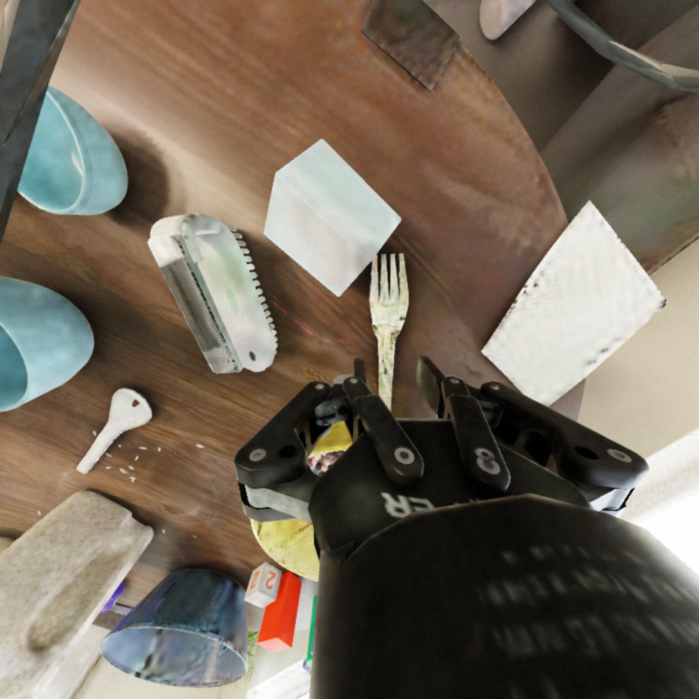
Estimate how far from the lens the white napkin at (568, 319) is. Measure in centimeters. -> 18.4
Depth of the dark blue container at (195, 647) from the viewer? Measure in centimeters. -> 32.9
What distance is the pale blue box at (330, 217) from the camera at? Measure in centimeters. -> 9.4
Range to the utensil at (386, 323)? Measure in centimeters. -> 17.1
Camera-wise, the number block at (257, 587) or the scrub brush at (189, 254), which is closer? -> scrub brush
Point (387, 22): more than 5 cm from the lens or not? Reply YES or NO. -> YES
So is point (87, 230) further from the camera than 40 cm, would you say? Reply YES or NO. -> NO
